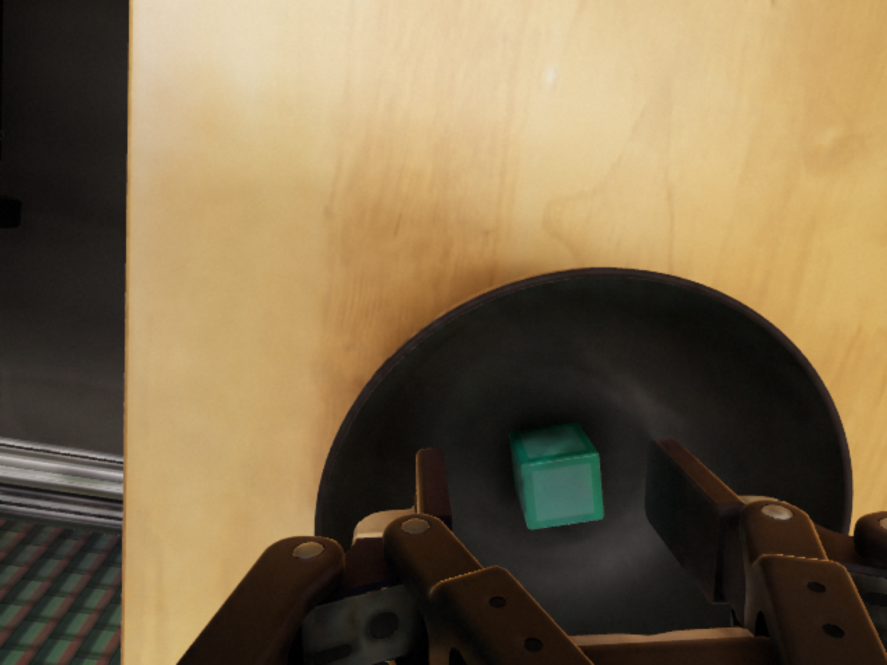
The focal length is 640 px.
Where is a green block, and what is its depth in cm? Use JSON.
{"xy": [542, 484], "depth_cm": 23.2}
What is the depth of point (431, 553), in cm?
10.6
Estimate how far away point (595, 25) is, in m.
0.228
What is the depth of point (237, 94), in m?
0.228
